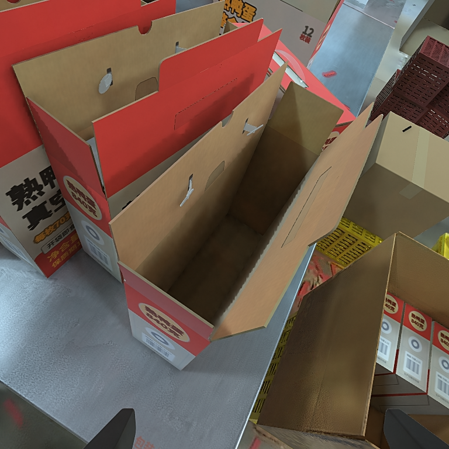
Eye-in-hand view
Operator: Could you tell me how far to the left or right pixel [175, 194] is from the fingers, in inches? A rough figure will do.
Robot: left: 2in
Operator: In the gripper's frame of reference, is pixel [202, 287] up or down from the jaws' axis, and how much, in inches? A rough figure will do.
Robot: down: 4in
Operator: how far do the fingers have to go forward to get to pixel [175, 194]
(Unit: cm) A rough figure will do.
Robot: 14cm
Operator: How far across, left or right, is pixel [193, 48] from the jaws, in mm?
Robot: left: 37mm
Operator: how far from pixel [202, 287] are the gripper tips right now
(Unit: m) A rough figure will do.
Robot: 0.38m
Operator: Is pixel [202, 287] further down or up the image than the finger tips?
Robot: up
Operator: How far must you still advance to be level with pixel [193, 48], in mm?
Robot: 169mm
